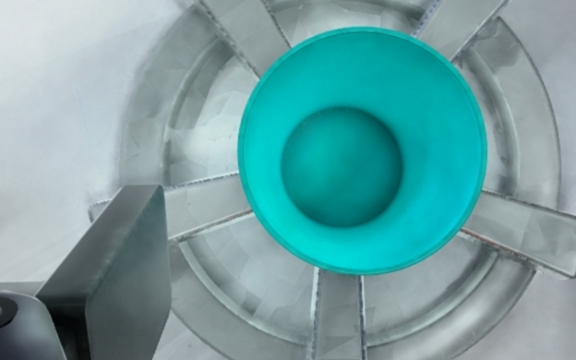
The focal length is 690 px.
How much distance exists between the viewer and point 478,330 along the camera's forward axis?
19.8 centimetres

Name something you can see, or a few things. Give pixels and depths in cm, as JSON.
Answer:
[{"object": "teal cup", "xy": [368, 150], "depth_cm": 19.8}]

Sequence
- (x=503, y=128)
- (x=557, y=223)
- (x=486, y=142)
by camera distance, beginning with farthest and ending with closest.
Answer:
(x=503, y=128)
(x=557, y=223)
(x=486, y=142)

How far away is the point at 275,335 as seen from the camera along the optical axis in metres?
0.200

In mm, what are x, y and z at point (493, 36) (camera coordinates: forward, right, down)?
(202, 61, -42)

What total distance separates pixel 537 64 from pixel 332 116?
69 mm

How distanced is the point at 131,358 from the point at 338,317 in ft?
0.349

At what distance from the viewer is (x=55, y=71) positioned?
0.215m

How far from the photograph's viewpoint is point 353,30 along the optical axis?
0.134 meters

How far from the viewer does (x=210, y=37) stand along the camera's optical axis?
203 millimetres

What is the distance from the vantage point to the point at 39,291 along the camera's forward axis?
0.071m

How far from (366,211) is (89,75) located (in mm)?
96

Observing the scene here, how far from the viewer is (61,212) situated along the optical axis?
214 mm

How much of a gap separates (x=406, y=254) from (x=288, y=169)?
68mm

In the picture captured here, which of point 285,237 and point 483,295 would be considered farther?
point 483,295

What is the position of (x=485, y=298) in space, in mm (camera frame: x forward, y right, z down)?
(199, 58, 35)

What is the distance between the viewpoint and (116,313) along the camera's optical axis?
80mm
